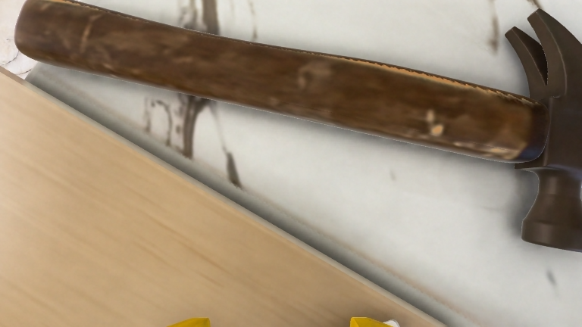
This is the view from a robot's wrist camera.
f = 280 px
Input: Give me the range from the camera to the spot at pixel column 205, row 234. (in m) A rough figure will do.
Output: 0.13 meters.
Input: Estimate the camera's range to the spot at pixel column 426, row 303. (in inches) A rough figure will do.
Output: 6 inches, roughly.
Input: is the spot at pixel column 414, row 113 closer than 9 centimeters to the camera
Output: No.
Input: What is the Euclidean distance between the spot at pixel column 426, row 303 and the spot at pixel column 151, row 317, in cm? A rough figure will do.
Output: Roughly 13 centimeters in a straight line.
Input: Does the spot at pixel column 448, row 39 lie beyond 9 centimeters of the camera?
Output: Yes.
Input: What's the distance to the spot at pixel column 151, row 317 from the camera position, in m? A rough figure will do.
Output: Depth: 0.13 meters.
